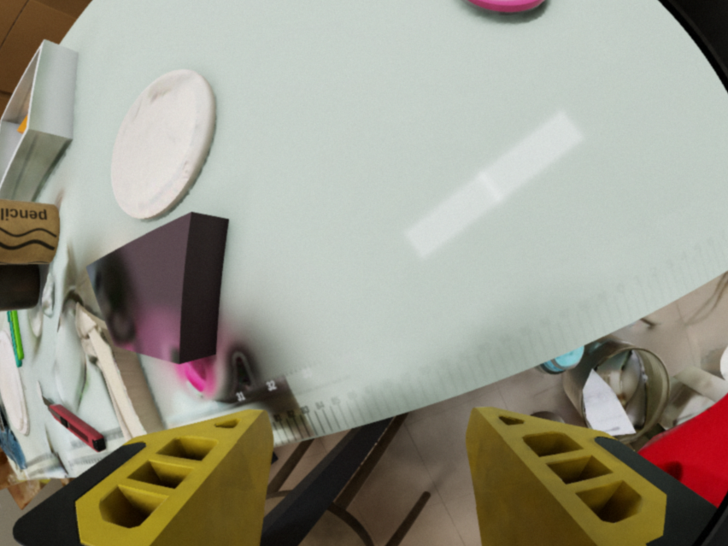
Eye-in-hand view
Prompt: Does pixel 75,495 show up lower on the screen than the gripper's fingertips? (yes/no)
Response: Yes.

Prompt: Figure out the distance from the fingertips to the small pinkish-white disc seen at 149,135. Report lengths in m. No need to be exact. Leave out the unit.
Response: 0.24

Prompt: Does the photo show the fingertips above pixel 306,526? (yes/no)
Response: Yes.

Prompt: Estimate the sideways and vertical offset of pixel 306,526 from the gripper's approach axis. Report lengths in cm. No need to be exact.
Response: left: 7 and down: 34

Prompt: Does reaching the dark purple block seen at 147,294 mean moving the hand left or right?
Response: left

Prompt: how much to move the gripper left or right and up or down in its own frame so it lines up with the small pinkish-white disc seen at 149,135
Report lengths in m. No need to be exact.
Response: left: 0.15 and up: 0.09

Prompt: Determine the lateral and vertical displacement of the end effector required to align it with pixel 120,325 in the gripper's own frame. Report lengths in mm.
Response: left: 159 and down: 27

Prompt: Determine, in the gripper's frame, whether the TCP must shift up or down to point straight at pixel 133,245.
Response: up

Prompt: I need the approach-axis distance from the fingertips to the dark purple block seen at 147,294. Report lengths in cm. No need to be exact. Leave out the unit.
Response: 9

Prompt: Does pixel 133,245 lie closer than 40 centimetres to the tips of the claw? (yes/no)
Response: Yes.

